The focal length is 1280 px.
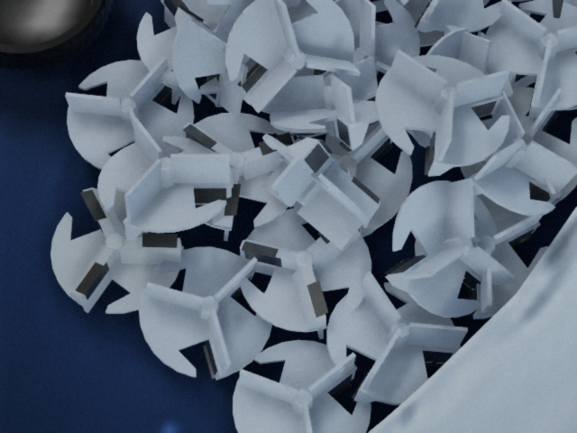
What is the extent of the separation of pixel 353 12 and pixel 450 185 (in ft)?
0.229

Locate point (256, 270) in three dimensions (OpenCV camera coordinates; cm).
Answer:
(-1.0, 1.7, 40.9)

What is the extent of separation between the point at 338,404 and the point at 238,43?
0.382 feet

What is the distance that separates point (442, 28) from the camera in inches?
16.55

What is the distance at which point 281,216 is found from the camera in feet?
1.354

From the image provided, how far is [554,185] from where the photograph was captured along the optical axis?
40.7 cm

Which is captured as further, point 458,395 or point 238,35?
point 238,35

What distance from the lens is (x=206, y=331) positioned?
0.399 metres

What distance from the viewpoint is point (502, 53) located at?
42.3 cm

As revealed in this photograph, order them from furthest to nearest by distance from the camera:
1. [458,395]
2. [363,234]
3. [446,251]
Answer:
[363,234] → [446,251] → [458,395]

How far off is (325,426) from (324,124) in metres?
0.095

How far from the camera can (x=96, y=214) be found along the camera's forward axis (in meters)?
0.404

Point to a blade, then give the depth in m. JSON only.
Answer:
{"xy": [471, 99], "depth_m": 0.398}

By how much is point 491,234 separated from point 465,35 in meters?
0.066

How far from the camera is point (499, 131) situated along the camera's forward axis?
395mm

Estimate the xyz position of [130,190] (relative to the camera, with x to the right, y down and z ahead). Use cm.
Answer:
(-4.7, -0.8, 38.2)

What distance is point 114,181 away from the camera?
0.401 m

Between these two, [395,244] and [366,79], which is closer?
[395,244]
